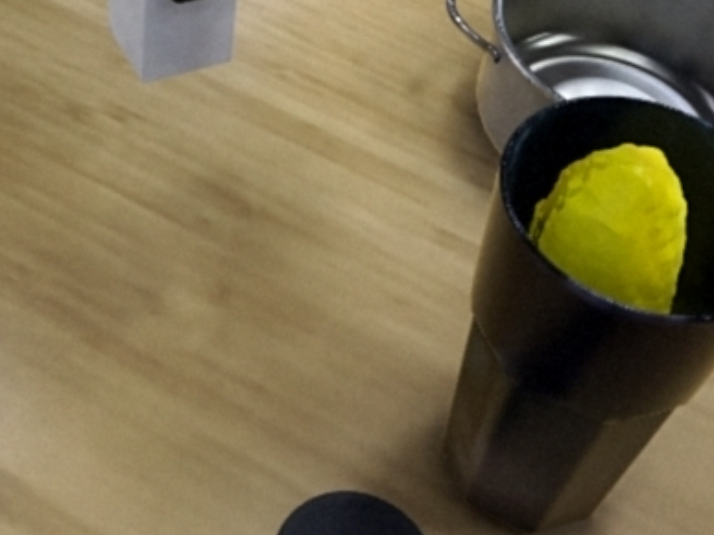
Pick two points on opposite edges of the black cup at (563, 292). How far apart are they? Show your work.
Actual size ~ 7.1 cm
Endpoints: (483, 229), (695, 395)
Size in the image = sqrt((695 - 483)**2 + (395 - 229)**2) = 269 px
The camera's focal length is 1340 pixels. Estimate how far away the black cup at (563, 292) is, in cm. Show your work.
Depth = focal length * actual size / size in the image = 1340 * 7.1 / 269 = 35.4 cm
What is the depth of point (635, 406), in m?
0.353
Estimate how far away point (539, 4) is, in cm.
56.9
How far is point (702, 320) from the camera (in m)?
0.321
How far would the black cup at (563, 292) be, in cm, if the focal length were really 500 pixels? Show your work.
Depth = focal length * actual size / size in the image = 500 * 7.1 / 269 = 13.2 cm
